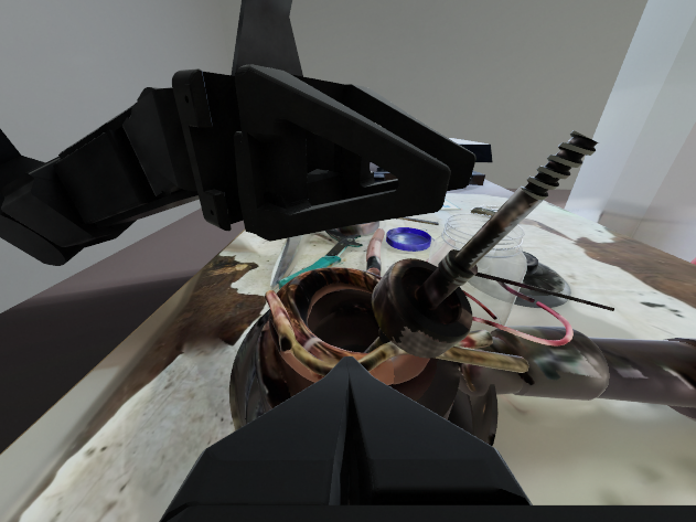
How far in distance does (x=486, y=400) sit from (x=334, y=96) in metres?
0.183

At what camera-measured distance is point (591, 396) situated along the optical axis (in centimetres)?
14.5

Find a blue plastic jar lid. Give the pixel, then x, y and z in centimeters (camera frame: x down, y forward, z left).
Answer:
(403, 236), at (-4.4, 43.7, -9.8)

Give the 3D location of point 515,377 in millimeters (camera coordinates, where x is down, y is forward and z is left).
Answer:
(64, 144, -94)

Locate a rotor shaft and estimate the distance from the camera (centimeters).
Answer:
[406,317], 10.9 centimeters

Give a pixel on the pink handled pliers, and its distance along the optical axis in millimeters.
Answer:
(376, 240), 386 millimeters

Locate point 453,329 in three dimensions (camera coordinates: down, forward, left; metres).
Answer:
(0.030, 0.113, -0.047)

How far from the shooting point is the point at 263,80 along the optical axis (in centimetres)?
7.9

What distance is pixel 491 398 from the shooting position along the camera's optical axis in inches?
5.37

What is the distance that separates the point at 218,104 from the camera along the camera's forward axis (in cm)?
10.1

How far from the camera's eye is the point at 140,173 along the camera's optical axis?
0.697 ft

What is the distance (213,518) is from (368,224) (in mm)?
428

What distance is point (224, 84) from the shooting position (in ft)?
0.328

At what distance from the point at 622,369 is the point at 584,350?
0.076ft

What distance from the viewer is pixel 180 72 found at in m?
0.089

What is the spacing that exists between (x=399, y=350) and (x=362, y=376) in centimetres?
5.4

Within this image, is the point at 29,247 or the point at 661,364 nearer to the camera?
the point at 661,364

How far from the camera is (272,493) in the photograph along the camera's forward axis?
0.031 m

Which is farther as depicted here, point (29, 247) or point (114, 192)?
point (29, 247)

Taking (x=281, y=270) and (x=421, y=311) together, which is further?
(x=281, y=270)
